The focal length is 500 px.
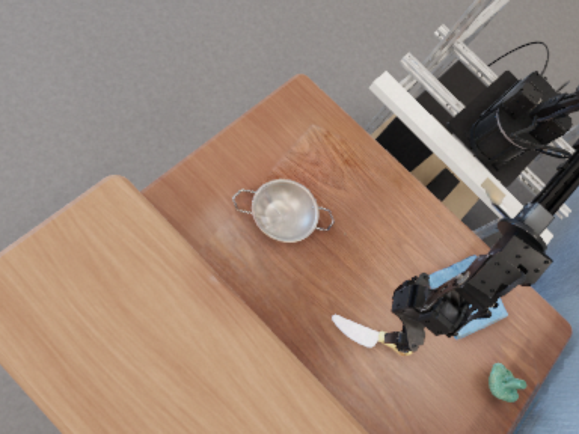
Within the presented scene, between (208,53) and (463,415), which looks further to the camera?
(208,53)

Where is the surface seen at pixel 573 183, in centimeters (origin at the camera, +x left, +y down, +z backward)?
(-29.2, -3.5, -52.1)

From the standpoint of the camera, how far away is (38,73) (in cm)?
135.2

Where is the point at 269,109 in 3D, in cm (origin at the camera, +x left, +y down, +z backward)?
(3.3, -17.4, -79.8)

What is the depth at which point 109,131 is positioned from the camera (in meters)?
1.351

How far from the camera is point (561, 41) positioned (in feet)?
6.688

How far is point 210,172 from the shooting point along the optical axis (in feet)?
2.394

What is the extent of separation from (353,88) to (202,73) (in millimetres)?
498

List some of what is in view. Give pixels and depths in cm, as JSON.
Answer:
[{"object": "toy knife", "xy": [362, 338], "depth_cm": 70.3}, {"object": "green broccoli", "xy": [499, 388], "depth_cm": 71.1}, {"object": "silver metal bowl", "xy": [296, 208], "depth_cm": 74.6}]

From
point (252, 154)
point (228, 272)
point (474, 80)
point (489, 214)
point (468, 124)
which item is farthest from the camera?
point (489, 214)

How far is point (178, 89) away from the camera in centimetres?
146.0

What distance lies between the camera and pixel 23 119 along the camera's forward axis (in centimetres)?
129.4

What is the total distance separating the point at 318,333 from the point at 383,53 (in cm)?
131.3

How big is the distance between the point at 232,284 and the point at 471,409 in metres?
0.385

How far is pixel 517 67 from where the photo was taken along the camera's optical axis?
1.912 meters

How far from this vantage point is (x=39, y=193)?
124.0cm

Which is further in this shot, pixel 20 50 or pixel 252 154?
pixel 20 50

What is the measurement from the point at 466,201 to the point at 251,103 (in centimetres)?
69.7
